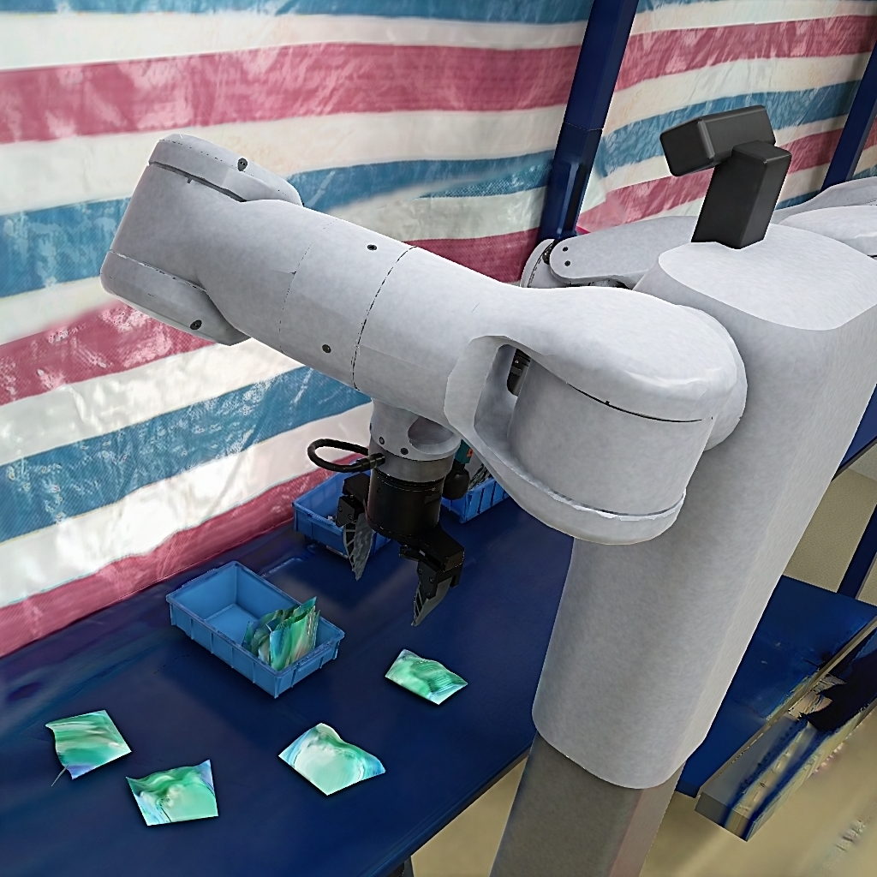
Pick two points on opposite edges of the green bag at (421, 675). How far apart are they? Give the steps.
True span ≈ 6.7 cm
Edge pixels: (395, 661), (454, 692)
Span in the image = √((454 − 395)² + (692 − 661)²) = 67 px
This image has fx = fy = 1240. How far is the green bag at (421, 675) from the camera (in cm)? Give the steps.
Distance = focal length × true span ÷ span in the image = 1240 × 6.7 ÷ 67 = 124.0 cm
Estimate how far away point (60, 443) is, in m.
1.140
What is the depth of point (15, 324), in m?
1.047
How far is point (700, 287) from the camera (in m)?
0.772
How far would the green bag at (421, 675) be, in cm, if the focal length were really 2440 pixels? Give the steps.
Distance = focal length × true span ÷ span in the image = 2440 × 6.7 ÷ 67 = 244.0 cm
